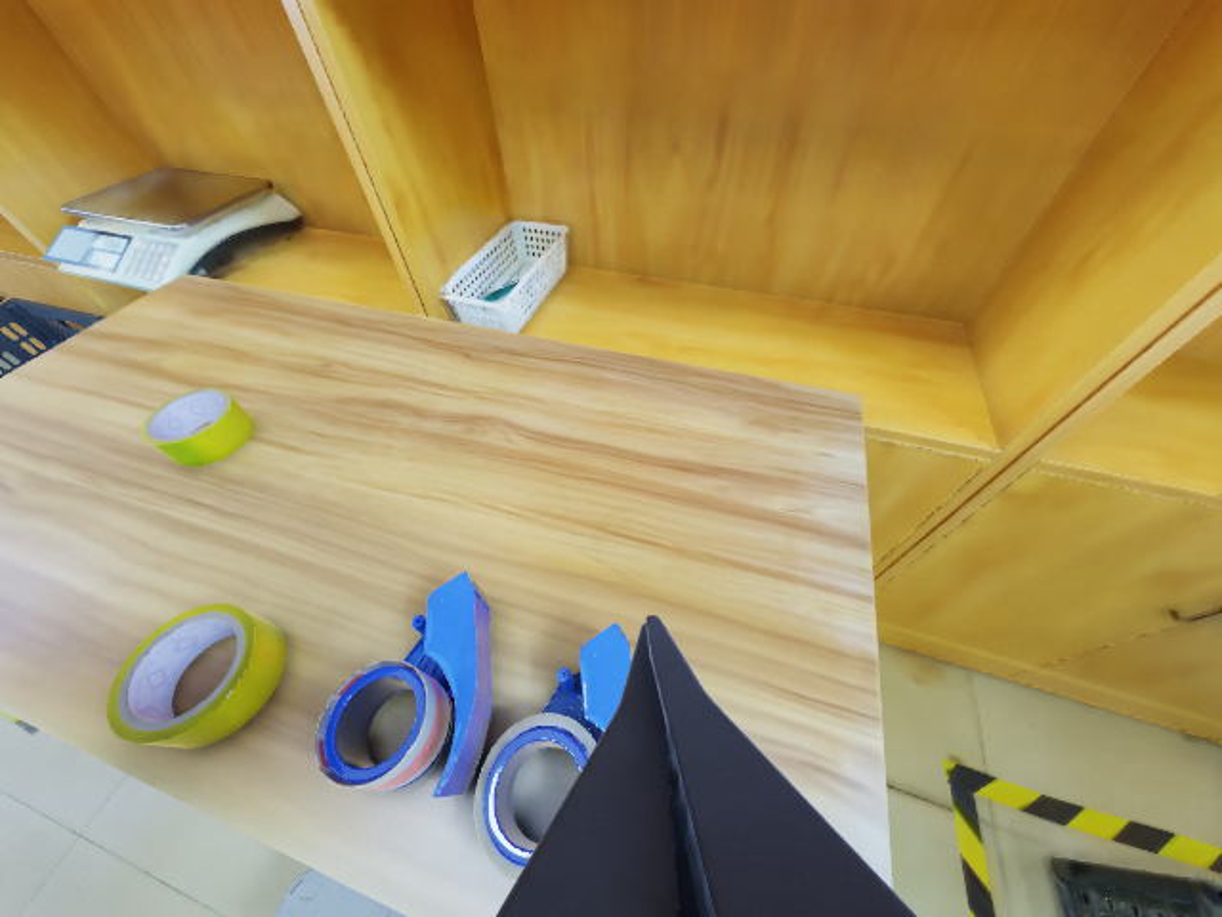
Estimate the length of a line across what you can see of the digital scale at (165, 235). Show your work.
Actual size ≈ 45.0 cm
Edges: (59, 268), (272, 188)
Size in the image = √((272 − 59)² + (268 − 188)²) = 228 px
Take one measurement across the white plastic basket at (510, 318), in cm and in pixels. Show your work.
Actual size ≈ 14.3 cm
Edges: (483, 246), (540, 303)
Size in the image = √((540 − 483)² + (303 − 246)²) = 81 px
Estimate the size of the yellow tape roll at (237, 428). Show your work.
Actual size ≈ 10.3 cm
Edges: (170, 399), (227, 456)
Size in the image = √((227 − 170)² + (456 − 399)²) = 81 px
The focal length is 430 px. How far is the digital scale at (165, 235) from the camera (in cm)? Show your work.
Distance from the camera = focal length × actual size ÷ size in the image = 430 × 45.0 ÷ 228 = 84.9 cm
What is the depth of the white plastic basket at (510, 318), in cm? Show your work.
Distance from the camera = focal length × actual size ÷ size in the image = 430 × 14.3 ÷ 81 = 75.9 cm
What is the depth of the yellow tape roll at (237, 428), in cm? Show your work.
Distance from the camera = focal length × actual size ÷ size in the image = 430 × 10.3 ÷ 81 = 54.7 cm
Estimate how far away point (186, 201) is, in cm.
87.4
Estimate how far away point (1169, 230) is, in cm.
40.1
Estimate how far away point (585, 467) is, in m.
0.51
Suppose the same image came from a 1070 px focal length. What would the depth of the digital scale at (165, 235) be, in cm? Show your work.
Distance from the camera = focal length × actual size ÷ size in the image = 1070 × 45.0 ÷ 228 = 211.2 cm
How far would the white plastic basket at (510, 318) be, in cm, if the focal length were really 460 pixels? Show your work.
Distance from the camera = focal length × actual size ÷ size in the image = 460 × 14.3 ÷ 81 = 81.2 cm
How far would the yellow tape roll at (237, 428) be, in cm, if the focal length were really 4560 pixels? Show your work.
Distance from the camera = focal length × actual size ÷ size in the image = 4560 × 10.3 ÷ 81 = 579.9 cm
